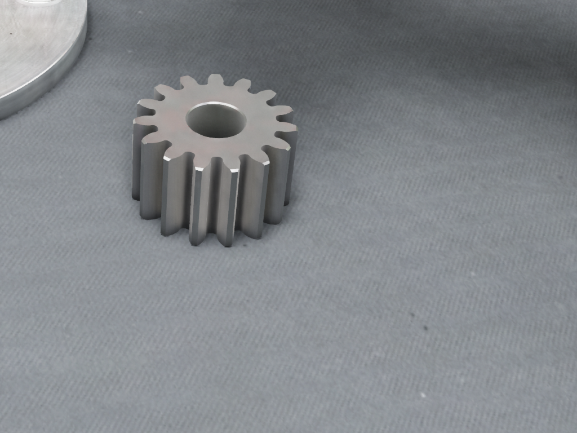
Input: Which is nearer to us in this shot, the surface at (204, 108) or the surface at (354, 102)?
Output: the surface at (204, 108)
Input: What distance separates the surface at (561, 88) from the camera? Answer in cm.
Output: 39.1 centimeters
Input: I'd like the distance from the camera to the metal gear at (211, 142). Answer in cm.
Output: 31.0 centimeters
Input: Which has the larger depth value, the surface at (181, 266) or the surface at (534, 160)?
Output: the surface at (534, 160)
